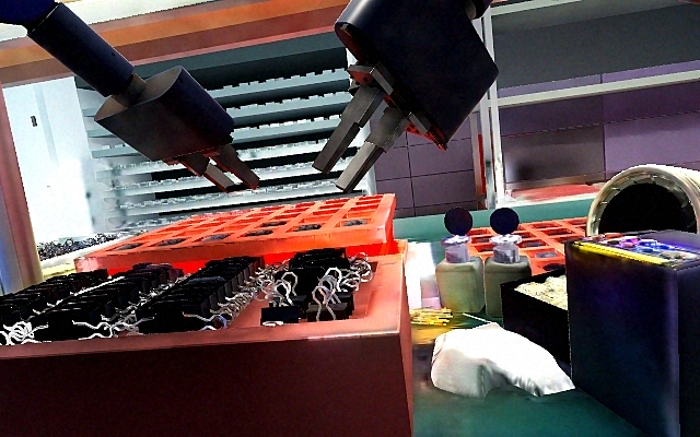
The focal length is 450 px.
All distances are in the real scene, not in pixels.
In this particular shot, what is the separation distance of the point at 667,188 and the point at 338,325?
1.219 feet

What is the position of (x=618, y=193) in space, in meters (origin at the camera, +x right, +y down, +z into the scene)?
(0.306, -0.028, 0.508)

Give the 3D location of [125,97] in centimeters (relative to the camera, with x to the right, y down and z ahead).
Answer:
(-24.3, -13.0, 48.1)

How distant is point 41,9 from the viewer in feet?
1.161

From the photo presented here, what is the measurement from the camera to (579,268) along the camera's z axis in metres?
0.353

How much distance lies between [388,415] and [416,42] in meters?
0.291

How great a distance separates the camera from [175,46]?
869 mm

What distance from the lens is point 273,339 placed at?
331 mm

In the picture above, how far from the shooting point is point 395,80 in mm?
367

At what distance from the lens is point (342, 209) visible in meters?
0.780

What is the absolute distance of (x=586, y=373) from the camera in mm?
364

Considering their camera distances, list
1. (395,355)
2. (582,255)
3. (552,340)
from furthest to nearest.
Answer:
(552,340)
(582,255)
(395,355)

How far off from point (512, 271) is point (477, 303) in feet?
0.208

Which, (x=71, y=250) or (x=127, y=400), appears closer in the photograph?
(x=127, y=400)

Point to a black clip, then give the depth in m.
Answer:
(270, 316), 0.365 m

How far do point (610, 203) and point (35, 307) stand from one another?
630 mm

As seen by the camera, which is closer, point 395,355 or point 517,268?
point 395,355

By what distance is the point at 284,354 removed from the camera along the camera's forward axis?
33.1 centimetres
